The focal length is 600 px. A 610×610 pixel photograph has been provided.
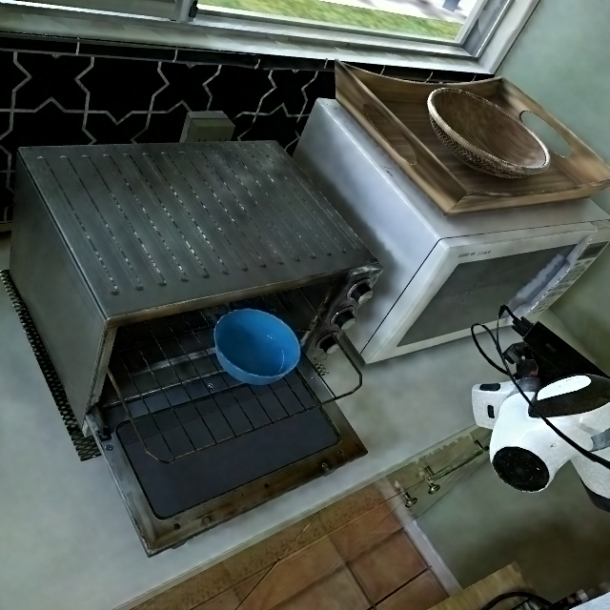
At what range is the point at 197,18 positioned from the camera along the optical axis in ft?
3.405

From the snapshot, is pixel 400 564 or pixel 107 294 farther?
pixel 400 564

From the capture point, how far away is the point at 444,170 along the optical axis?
899 millimetres

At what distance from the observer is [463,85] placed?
1.264m

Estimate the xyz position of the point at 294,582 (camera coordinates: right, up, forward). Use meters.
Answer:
(-0.026, -0.653, 1.417)

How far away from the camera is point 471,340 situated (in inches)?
49.96

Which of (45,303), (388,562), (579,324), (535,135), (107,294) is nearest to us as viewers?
(107,294)

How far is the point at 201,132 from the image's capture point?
1038 mm

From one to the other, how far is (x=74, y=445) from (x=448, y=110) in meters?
0.880

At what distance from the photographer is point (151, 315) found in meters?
0.670

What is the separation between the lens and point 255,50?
3.415 feet

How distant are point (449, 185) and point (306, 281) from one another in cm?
27.7

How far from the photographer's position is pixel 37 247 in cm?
77.6

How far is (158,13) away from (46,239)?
1.450 feet

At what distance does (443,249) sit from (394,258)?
104 mm

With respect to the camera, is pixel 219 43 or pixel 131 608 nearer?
pixel 131 608

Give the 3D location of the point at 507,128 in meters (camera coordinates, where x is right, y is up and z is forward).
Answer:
(0.397, 0.346, 1.181)
